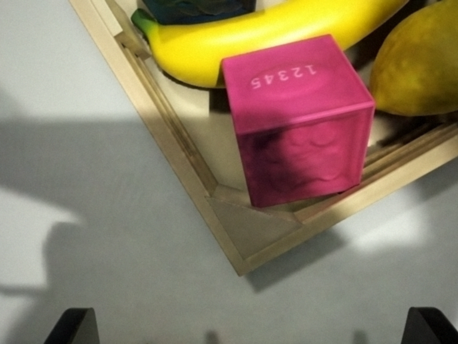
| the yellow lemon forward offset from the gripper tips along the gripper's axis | 0.063 m |
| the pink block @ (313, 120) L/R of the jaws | right |
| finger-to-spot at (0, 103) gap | 0.200 m |
